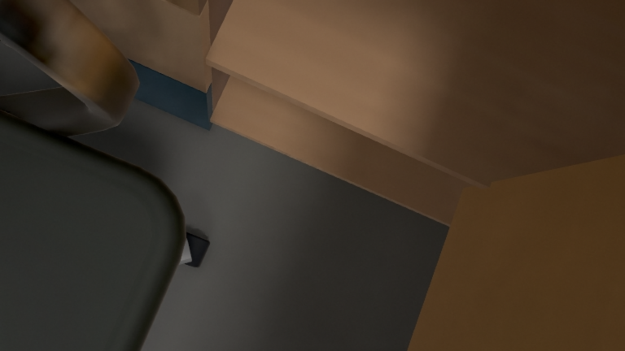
> Report the depth value at point (x=37, y=93). Round it.
I'd say 48 centimetres.
> Estimate how far from the lens point (x=111, y=54) is. Round it.
Its depth is about 36 centimetres.
> Camera-to-point (x=44, y=23) range? Round it.
Depth: 31 centimetres.
> Is point (x=207, y=66) farther from the camera than point (x=175, y=207), or is it the other way around?
I think point (x=207, y=66).
> Along the viewing direction, how far away is point (x=172, y=252)? Round it.
Somewhere near 47 centimetres.
